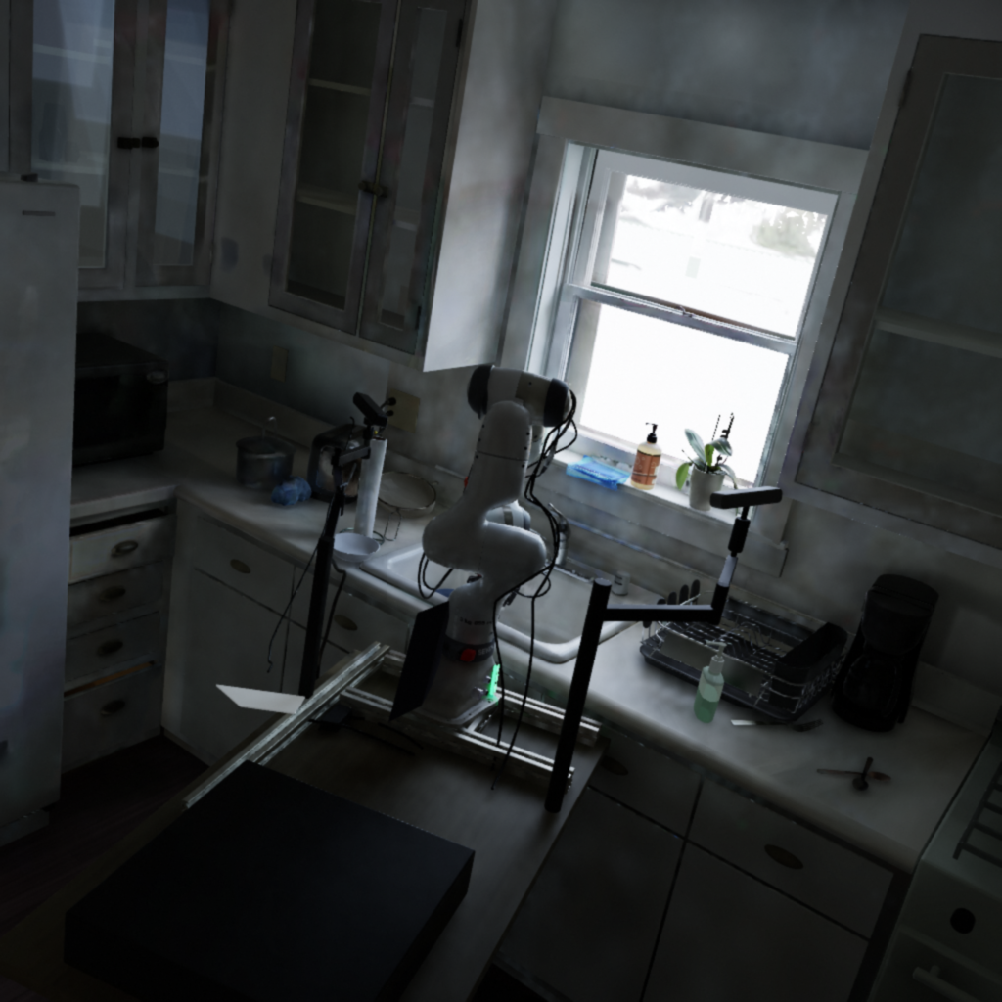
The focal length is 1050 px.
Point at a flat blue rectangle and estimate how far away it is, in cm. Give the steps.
Pixel: (587, 470)
Endpoints: (569, 462), (626, 481)
Size in the image = √((626 − 569)² + (481 − 462)²) = 60 px
Actual size ≈ 17.3 cm
Distance = focal length × actual size / size in the image = 1050 × 17.3 / 60 = 302.8 cm
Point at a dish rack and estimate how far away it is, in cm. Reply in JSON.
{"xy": [795, 678], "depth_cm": 221.9}
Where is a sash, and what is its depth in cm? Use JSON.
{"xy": [619, 302], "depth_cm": 286.7}
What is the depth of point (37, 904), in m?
2.65
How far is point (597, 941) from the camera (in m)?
2.41
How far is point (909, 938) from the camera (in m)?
1.92
